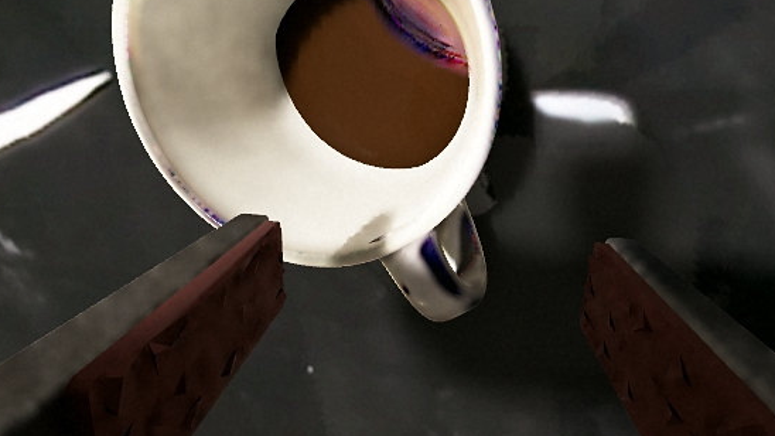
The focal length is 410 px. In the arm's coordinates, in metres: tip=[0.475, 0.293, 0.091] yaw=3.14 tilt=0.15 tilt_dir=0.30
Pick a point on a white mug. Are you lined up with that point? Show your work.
White mug: pixel (323, 4)
Going straight down, the gripper lands at: (474, 162)
Offset right in the image ≈ -0.053 m
Offset up in the image ≈ 0.051 m
Image right, in the arm's axes = (cos(yaw), sin(yaw)) = (cos(3.14), sin(3.14)) = (-1.000, 0.002)
Image up, in the arm's axes = (-sin(yaw), cos(yaw)) = (-0.002, -1.000)
Move = offset right × image right + offset up × image up = -0.053 × (-1.000, 0.002) + 0.051 × (-0.002, -1.000) = (0.053, -0.051) m
Target = tip + move = (0.475, 0.293) + (0.053, -0.051) = (0.528, 0.242) m
Length of the move = √(0.053² + (-0.051)²) = 0.074 m
Lined up (within 0.02 m)? 0.074 ≥ 0.02, so no
